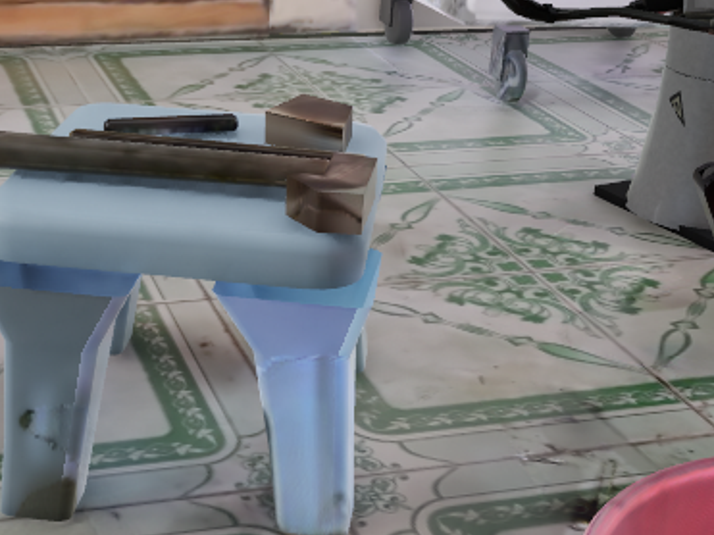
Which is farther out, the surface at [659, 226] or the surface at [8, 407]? the surface at [659, 226]
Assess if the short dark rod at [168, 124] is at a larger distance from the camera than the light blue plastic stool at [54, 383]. yes
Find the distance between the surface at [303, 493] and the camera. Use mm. ~805 mm
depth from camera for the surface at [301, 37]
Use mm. ~1991 mm
